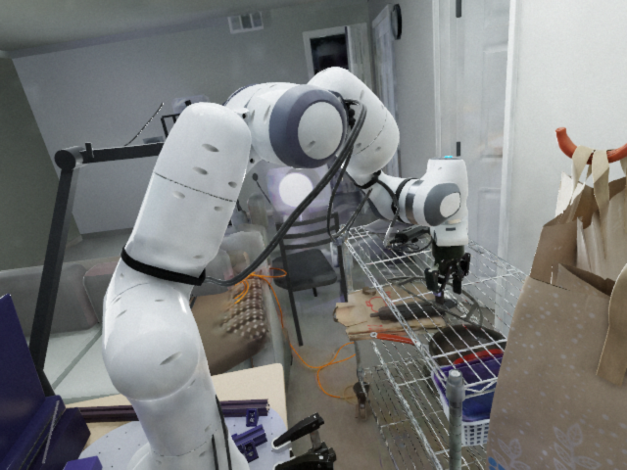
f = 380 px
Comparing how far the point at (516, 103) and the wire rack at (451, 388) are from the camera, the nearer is the wire rack at (451, 388).
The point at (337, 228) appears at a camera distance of 7.2 ft.
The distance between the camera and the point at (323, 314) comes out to 9.1 ft.
